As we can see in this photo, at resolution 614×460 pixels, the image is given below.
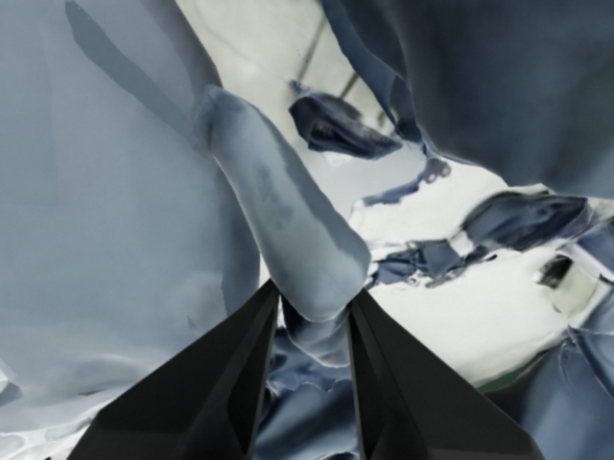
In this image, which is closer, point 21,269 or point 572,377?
point 21,269

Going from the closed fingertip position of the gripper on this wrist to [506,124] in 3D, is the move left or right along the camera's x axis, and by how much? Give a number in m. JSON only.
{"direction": "right", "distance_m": 0.044}

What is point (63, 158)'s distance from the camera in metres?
0.116

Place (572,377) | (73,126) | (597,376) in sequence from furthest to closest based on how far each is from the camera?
(572,377)
(597,376)
(73,126)

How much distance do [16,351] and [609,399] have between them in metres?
0.913

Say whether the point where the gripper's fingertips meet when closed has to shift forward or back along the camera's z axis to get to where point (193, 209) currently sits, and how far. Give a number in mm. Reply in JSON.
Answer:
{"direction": "forward", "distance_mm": 21}

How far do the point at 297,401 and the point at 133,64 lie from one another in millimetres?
575

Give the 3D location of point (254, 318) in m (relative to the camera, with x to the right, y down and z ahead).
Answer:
(-0.017, 0.029, 0.075)

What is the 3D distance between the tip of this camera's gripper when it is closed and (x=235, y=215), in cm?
6.8

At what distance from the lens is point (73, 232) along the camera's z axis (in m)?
0.119

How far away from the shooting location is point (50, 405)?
0.444 feet

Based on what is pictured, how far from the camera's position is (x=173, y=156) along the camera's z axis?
0.134 metres

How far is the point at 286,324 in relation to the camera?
0.100 metres

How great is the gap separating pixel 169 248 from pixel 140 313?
0.040m

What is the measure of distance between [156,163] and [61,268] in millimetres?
71

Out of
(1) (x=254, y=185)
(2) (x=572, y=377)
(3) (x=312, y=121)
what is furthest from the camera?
(2) (x=572, y=377)

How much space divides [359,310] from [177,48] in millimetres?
172

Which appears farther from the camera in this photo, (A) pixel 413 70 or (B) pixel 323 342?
(B) pixel 323 342

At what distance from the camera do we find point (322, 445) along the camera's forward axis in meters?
0.399

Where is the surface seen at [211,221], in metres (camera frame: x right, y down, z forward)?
(-0.056, -0.005, 0.135)

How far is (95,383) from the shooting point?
14.3 centimetres

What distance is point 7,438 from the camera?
414 mm

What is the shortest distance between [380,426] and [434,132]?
108 mm

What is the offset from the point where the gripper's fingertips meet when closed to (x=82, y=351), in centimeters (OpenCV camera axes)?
(-12.2, 3.8, 0.9)

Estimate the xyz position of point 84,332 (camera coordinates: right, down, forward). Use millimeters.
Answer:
(-116, 53, 121)

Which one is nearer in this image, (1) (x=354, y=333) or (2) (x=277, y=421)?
(1) (x=354, y=333)

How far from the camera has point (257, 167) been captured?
0.219ft
